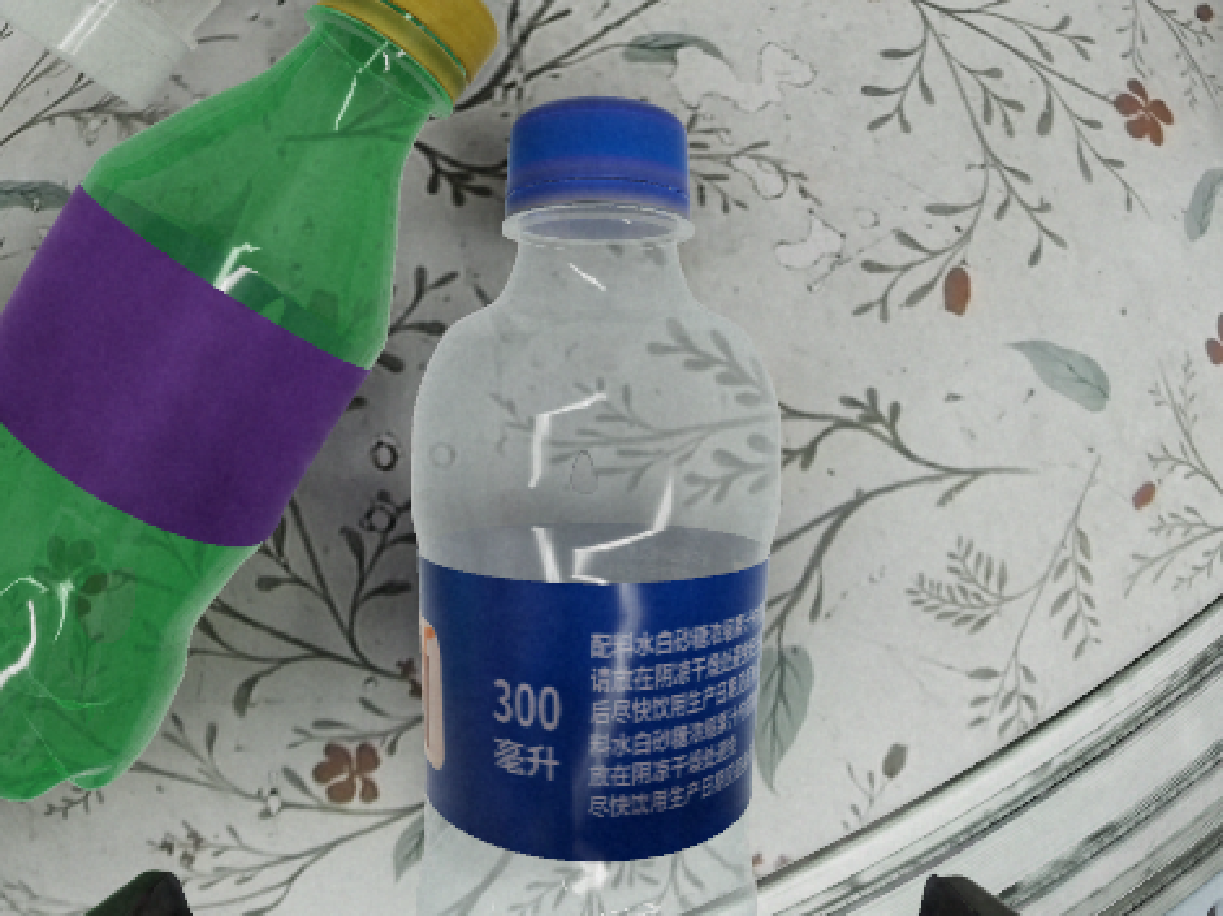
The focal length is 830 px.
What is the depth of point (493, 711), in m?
0.113
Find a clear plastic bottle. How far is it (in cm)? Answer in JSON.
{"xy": [615, 383], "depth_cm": 10.6}
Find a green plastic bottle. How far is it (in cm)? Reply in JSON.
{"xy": [183, 292], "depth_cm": 10.1}
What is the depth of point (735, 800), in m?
0.122
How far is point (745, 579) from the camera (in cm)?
11.7
